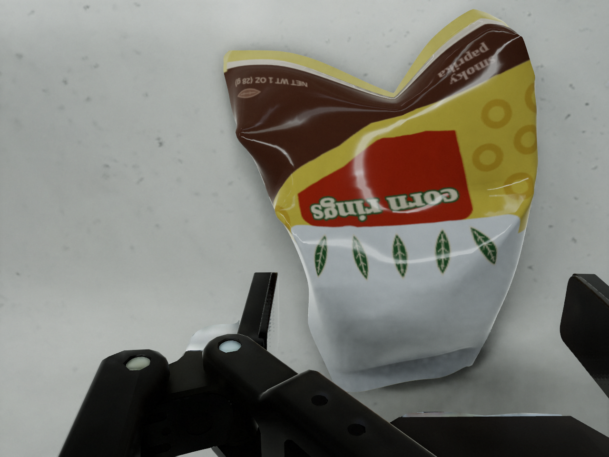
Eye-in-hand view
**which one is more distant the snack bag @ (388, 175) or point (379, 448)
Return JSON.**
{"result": "snack bag @ (388, 175)"}

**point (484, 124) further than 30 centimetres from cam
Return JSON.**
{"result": false}

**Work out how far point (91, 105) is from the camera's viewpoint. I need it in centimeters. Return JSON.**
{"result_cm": 22.2}

